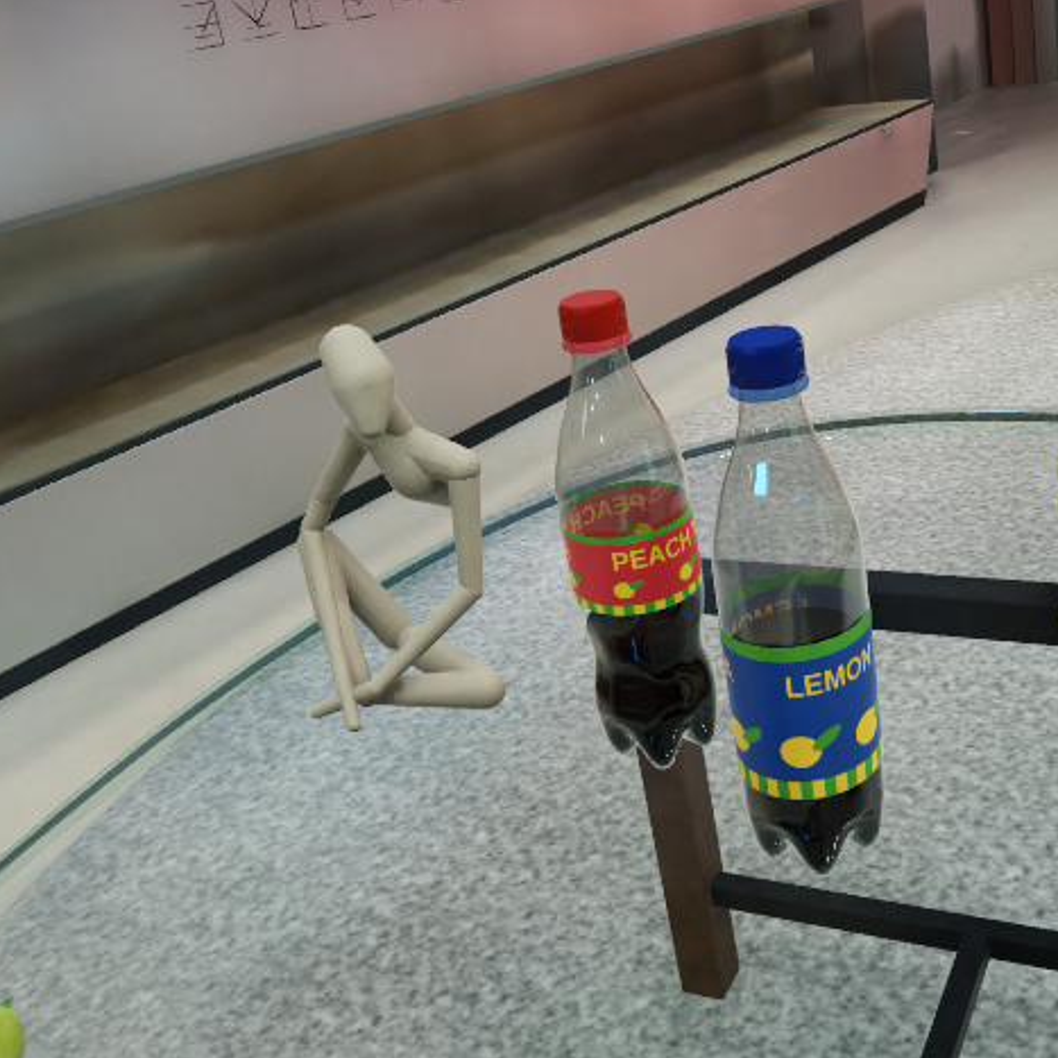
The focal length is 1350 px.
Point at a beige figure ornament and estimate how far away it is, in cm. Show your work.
Position in the image: (451, 472)
Edge pixels: (379, 349), (408, 706)
Size in pixels = sqrt((408 - 379)^2 + (706 - 349)^2) = 358 px
Physical size ≈ 19.5 cm
Depth = focal length * physical size / size in pixels = 1350 * 19.5 / 358 = 73.5 cm
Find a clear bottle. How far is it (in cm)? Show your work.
Position in the image: (798, 712)
Edge pixels: (720, 636), (872, 618)
Size in pixels = sqrt((872 - 720)^2 + (636 - 618)^2) = 153 px
Physical size ≈ 6.0 cm
Depth = focal length * physical size / size in pixels = 1350 * 6.0 / 153 = 52.9 cm
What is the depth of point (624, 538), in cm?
60.3
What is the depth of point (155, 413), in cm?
183.8
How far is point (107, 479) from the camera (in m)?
1.717
